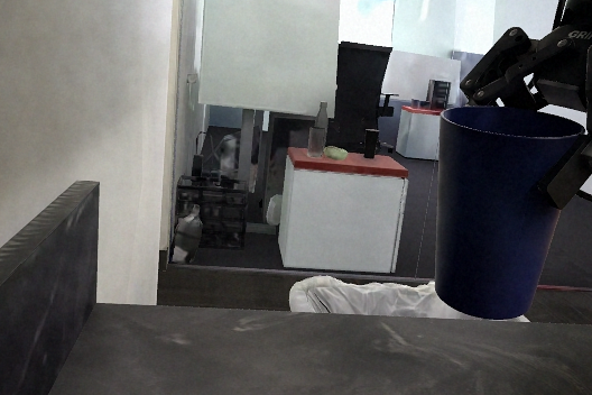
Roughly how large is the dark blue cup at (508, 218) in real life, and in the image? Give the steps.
True size ≈ 13.5 cm
Edges: (506, 319), (512, 107)
Size in pixels = √((512 - 506)² + (319 - 107)²) = 212 px
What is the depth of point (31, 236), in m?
0.305
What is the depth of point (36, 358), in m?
0.305
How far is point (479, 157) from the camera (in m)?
0.314
